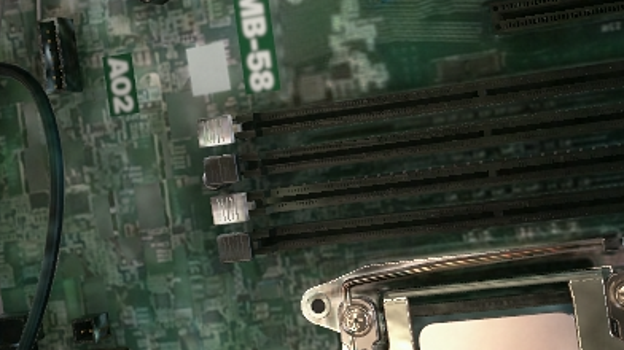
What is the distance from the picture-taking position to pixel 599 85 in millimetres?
259

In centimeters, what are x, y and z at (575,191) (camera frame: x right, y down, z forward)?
(6.6, 0.4, 26.4)

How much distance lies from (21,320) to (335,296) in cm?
9.0

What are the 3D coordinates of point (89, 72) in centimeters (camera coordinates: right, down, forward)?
(-6.3, -2.9, 30.4)

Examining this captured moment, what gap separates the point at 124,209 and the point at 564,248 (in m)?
0.12

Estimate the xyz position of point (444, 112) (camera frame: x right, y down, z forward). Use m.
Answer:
(0.035, -0.016, 0.275)

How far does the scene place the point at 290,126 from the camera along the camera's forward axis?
0.927 ft

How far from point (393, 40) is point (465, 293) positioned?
0.225 ft

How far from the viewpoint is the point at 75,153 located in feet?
1.01

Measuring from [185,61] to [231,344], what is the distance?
3.12 inches

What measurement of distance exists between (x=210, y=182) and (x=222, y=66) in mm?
34

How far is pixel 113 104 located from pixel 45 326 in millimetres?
68

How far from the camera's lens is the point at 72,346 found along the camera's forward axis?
31.1 centimetres

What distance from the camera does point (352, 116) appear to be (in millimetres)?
277

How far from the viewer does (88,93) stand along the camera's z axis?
30.4 centimetres

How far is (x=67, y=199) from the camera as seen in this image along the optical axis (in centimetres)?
30.9

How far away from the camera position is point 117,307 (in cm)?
30.7

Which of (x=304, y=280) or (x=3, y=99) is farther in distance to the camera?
(x=3, y=99)

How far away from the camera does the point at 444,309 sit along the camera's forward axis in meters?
0.28
